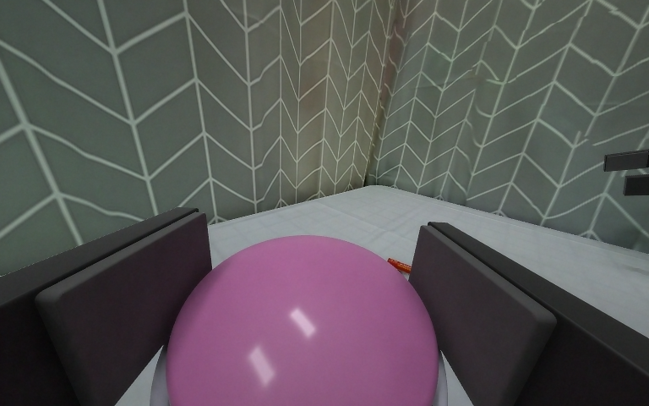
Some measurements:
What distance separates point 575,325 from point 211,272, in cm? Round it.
8
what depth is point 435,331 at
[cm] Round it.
5
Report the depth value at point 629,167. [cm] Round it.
31
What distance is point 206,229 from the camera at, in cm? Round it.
6
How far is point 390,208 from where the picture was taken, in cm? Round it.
46
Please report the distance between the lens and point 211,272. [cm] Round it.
6
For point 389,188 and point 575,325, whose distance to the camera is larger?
point 389,188
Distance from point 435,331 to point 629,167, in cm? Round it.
54
